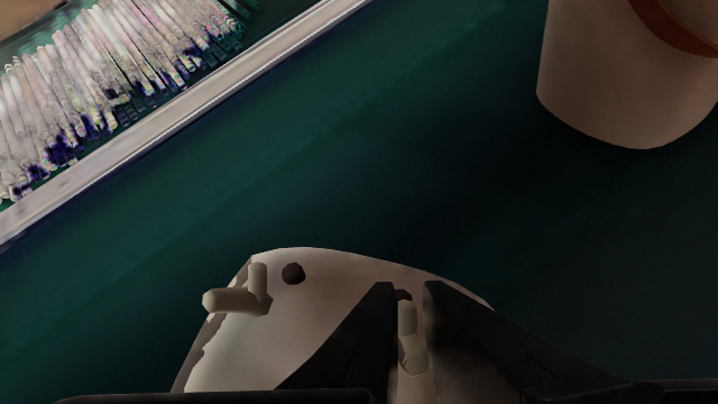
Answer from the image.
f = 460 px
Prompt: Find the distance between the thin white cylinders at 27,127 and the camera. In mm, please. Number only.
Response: 423

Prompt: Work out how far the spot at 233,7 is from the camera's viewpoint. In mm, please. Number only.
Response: 486

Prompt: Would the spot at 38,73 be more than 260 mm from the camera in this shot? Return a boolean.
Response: True

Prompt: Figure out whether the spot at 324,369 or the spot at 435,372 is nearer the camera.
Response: spot at 324,369

